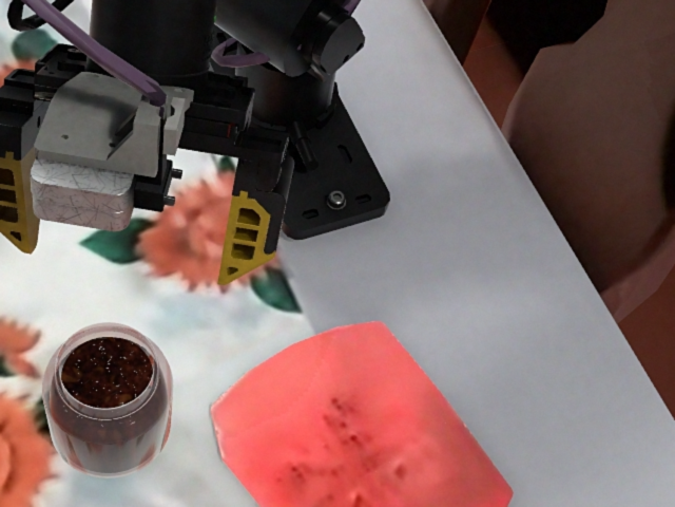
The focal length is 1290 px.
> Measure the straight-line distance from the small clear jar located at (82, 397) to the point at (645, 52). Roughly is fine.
~36 cm
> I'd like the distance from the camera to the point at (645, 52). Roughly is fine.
~73 cm
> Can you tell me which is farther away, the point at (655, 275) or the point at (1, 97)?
The point at (655, 275)
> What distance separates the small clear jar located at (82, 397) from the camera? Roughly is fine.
~66 cm
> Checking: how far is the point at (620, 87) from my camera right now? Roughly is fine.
~75 cm
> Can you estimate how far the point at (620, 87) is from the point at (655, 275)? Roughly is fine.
~12 cm
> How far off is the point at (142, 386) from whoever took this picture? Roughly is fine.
~67 cm
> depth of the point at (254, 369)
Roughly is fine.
~73 cm
